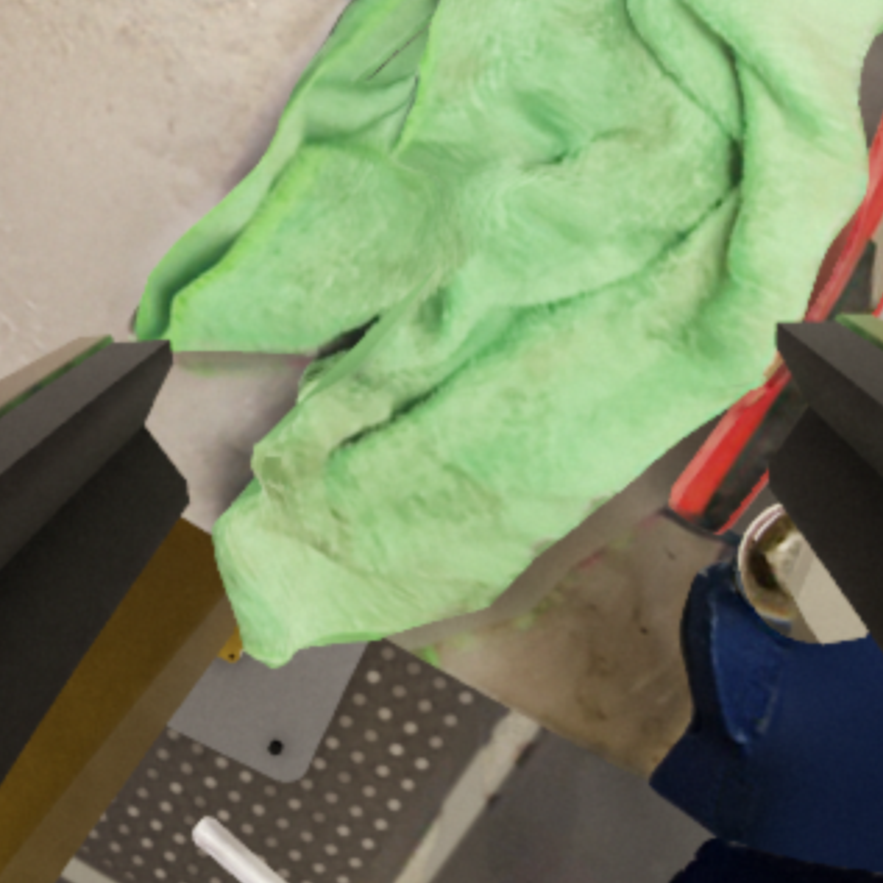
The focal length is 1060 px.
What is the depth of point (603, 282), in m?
0.256
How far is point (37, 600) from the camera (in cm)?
8.2
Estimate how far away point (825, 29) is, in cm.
22.5
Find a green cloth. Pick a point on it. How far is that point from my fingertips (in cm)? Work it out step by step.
Where the fingertips would meet: pixel (475, 393), depth ~ 12.8 cm
Green cloth: pixel (580, 98), depth ~ 24.3 cm
Forward = object depth - fingertip depth = 24.3 - 12.8 = 11.5 cm
Right of the fingertips ~ 1.5 cm
Down from the fingertips ~ -8.0 cm
Total distance = sqrt(forward**2 + right**2 + down**2) = sqrt(11.5**2 + 1.5**2 + (-8.0)**2) = 14.1 cm
